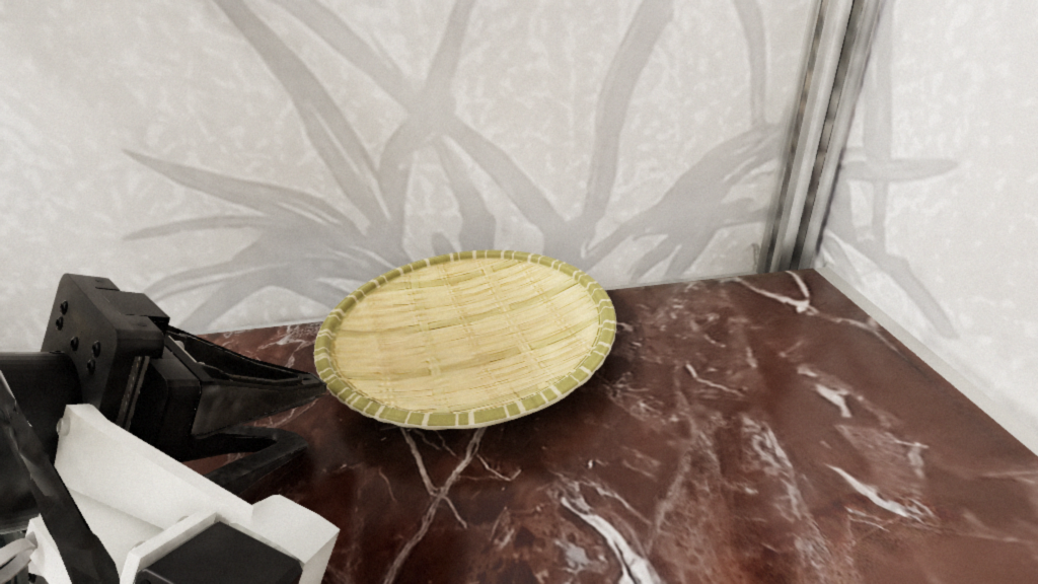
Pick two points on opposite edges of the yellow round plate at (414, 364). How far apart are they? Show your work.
Real size: about 17.1 cm
Edges: (315, 365), (615, 315)
Size in the image = sqrt((615 - 315)^2 + (365 - 315)^2) = 304 px
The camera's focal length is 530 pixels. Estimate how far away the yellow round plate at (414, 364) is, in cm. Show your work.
Depth = focal length * real size / size in the image = 530 * 17.1 / 304 = 29.8 cm
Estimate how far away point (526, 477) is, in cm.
24.7
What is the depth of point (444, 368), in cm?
30.5
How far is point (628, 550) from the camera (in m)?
0.213
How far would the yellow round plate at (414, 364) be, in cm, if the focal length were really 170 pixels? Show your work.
Depth = focal length * real size / size in the image = 170 * 17.1 / 304 = 9.6 cm
